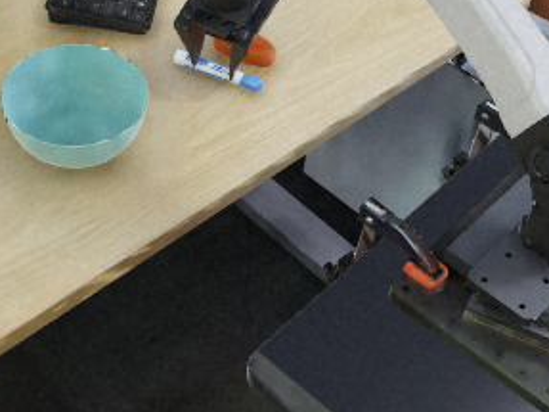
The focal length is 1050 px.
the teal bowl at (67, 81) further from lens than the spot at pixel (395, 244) Yes.
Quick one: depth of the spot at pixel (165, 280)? 6.9 feet.
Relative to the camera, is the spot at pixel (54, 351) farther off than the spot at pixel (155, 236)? Yes.
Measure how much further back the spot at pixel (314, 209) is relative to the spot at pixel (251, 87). Just about 3.0 feet.
